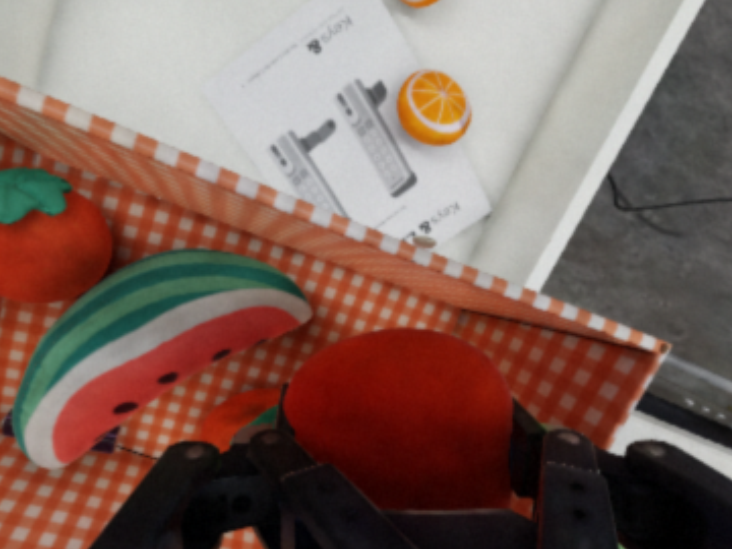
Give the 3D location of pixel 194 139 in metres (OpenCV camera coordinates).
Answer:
(-0.136, -0.101, 0.346)

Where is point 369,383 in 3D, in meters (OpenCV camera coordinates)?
(0.000, 0.030, 0.118)

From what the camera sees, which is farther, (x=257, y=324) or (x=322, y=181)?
(x=322, y=181)

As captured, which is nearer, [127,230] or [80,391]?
[80,391]

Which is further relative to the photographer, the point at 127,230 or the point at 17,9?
the point at 17,9

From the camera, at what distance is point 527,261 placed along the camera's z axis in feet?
1.137

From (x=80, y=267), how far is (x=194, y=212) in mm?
55

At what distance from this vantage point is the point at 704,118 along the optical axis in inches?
51.62

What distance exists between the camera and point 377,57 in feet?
1.188

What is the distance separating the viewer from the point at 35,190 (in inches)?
5.89

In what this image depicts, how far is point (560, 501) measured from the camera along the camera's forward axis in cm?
8.7

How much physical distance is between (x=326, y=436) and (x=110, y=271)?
0.461 ft

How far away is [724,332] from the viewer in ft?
4.893

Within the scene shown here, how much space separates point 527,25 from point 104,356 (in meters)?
0.397

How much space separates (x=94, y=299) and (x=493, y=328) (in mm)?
175

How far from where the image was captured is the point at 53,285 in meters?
0.157

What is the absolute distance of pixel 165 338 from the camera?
15.7 cm
